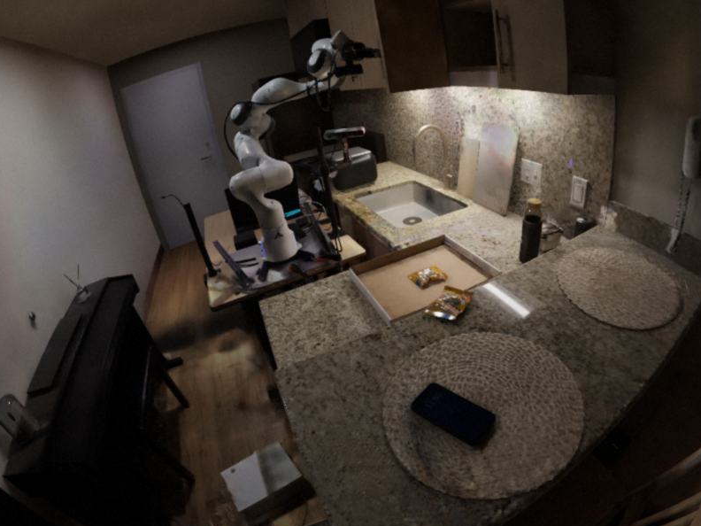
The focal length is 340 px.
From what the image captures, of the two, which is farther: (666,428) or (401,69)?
(401,69)

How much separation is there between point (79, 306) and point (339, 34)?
6.133ft

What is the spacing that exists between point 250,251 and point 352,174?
75.4 centimetres

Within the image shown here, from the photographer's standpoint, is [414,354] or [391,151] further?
[391,151]

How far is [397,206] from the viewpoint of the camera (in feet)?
6.682

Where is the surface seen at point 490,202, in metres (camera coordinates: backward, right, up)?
(-1.461, 0.653, 0.281)

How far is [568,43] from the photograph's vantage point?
59.6 centimetres

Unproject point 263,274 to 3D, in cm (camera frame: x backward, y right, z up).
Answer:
(-134.4, -35.5, -4.6)

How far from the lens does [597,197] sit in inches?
37.72

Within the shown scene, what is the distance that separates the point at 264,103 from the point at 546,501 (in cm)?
165.6

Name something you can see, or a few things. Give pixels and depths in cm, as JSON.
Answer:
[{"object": "cabinet door", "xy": [402, 35], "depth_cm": 94.0}, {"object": "clear dome", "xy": [15, 421], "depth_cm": 64.7}, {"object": "black furniture", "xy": [143, 367], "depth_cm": 141.9}, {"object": "woven placemat", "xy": [537, 452], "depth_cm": 42.9}, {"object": "white box", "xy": [267, 489], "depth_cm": 118.9}]

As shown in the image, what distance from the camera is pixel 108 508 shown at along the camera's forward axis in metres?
0.777

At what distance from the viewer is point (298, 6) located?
87.90 inches

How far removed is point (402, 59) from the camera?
980 mm

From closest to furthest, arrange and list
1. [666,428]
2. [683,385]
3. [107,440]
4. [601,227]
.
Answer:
1. [666,428]
2. [683,385]
3. [601,227]
4. [107,440]

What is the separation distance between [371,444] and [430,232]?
1013mm

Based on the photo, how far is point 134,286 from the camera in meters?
1.751

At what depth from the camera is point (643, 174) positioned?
76.9 cm
